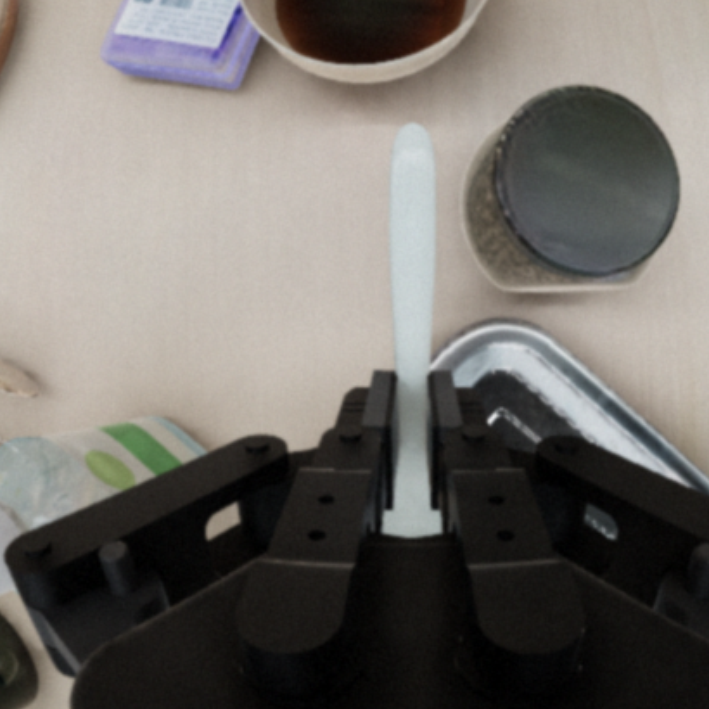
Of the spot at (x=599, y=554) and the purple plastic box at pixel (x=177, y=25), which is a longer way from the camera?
It's the purple plastic box at pixel (x=177, y=25).
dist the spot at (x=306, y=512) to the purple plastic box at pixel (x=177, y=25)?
~259 millimetres
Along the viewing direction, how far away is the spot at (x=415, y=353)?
The camera is 146 millimetres from the spot at (x=415, y=353).
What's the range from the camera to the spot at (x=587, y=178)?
It's roughly 168 millimetres from the lens.
